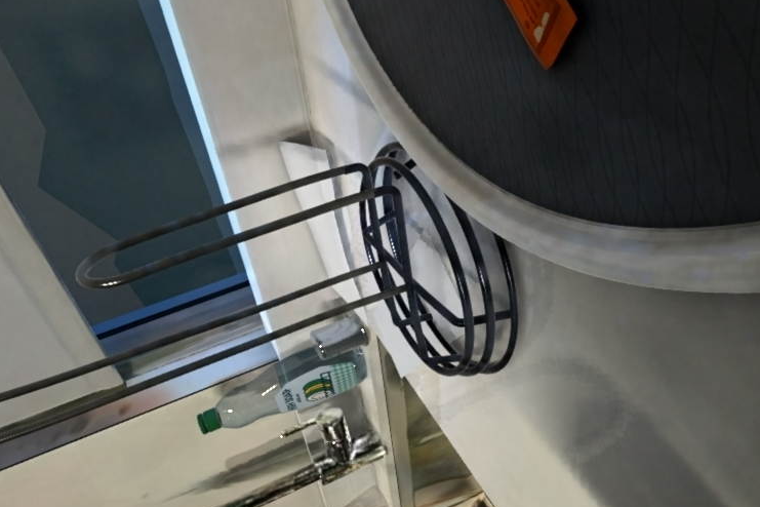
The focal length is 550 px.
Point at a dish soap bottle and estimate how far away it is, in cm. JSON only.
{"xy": [312, 375], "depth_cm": 71.1}
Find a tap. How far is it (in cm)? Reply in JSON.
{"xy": [331, 420], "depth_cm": 78.3}
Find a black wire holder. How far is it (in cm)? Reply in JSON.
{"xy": [401, 236], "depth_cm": 32.6}
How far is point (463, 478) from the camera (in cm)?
101.3
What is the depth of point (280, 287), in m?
0.678
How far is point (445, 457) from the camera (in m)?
0.941
